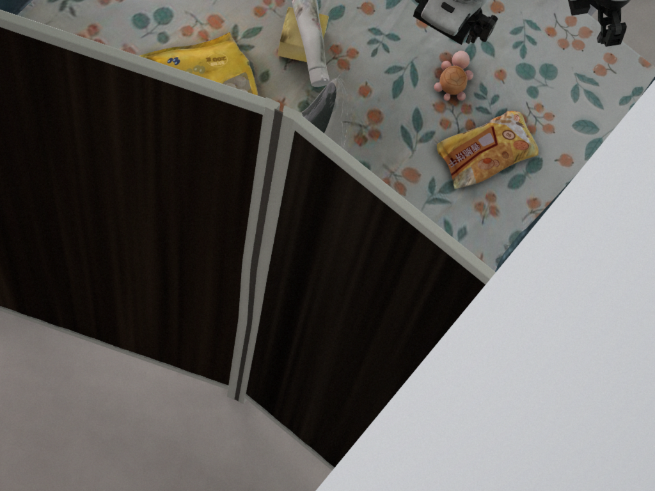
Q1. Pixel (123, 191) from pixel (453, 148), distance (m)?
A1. 0.73

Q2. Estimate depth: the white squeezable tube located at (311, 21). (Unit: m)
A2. 3.62

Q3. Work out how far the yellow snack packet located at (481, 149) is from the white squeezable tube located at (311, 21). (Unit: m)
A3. 0.36

